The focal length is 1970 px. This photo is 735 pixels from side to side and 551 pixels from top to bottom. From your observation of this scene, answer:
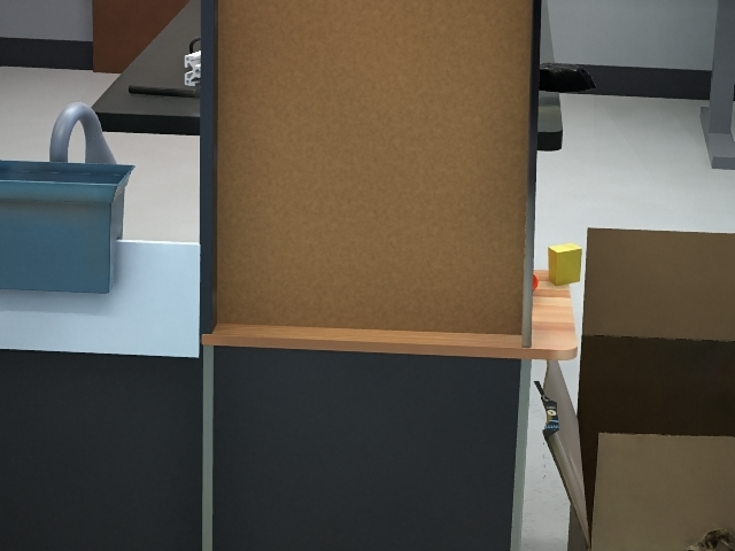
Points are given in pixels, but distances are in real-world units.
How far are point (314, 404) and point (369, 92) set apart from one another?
1.115ft

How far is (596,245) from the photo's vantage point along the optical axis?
9.315 feet

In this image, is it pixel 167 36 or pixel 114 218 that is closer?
pixel 114 218

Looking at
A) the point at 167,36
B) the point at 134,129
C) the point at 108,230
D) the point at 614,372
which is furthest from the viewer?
the point at 167,36

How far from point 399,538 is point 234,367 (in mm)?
262

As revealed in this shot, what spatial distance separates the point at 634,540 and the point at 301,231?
626 mm

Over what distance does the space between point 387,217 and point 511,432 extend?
265mm

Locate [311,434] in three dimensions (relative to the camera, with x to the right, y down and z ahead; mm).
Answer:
(-60, 171, 2111)

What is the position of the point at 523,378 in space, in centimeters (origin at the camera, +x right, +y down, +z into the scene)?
(16.4, 10.8, 207.7)

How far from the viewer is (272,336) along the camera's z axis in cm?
207.9

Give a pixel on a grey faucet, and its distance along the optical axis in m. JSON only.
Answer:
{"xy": [57, 145], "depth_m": 2.105}

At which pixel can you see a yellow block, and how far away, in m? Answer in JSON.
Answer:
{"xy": [569, 256], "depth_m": 2.279}

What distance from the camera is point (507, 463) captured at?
2.107 meters

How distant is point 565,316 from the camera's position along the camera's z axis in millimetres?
2173

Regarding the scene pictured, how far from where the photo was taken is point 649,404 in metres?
2.817

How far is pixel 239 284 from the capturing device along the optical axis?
2.103m

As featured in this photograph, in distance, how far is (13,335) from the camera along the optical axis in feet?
6.871

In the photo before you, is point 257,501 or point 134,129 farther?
point 134,129

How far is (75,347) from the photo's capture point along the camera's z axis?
2094 millimetres
